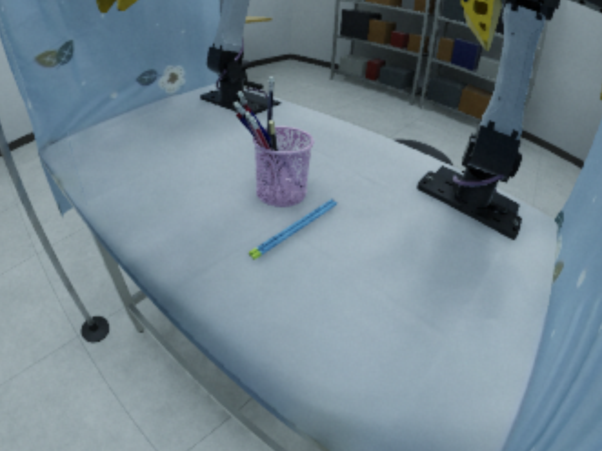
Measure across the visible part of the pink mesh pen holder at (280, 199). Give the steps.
Actual size ≈ 12.8 cm
Opposite edges: (283, 125), (283, 207)
Size in the image = 207 - 125 = 82 px
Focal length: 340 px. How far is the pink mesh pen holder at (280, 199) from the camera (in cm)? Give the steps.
Depth = focal length * actual size / size in the image = 340 * 12.8 / 82 = 53.1 cm
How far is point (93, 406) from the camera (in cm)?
89.7
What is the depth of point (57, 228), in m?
1.589
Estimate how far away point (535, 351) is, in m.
0.288
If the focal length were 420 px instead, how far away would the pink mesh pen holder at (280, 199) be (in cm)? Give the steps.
Depth = focal length * actual size / size in the image = 420 * 12.8 / 82 = 65.6 cm
